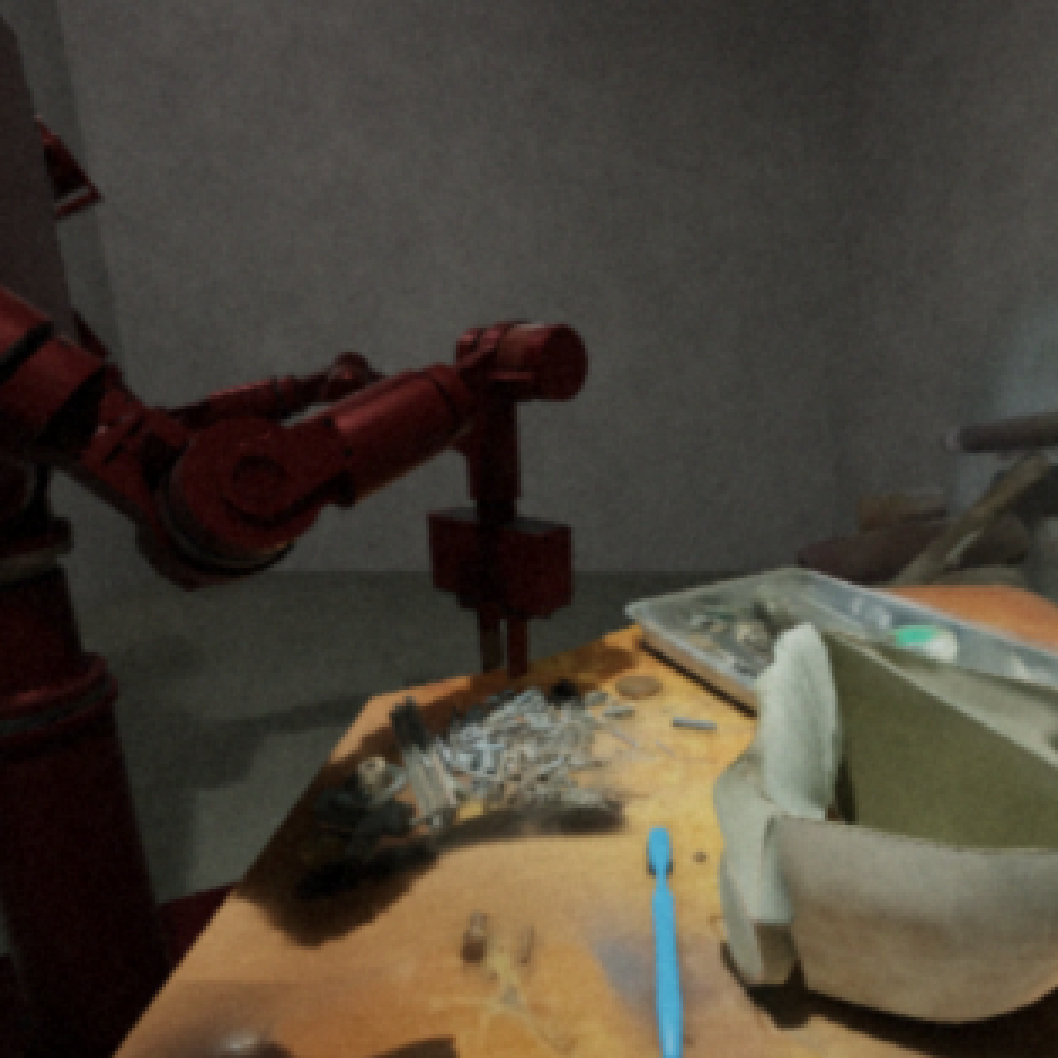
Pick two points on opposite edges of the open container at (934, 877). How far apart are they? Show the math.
Physical size: about 22.1 cm
Opposite edges: (925, 1020), (1013, 676)
Size in the image = sqrt((1013 - 925)^2 + (1020 - 676)^2) = 355 px
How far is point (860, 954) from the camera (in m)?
0.387
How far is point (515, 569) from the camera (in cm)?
67.3
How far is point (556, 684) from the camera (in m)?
0.781
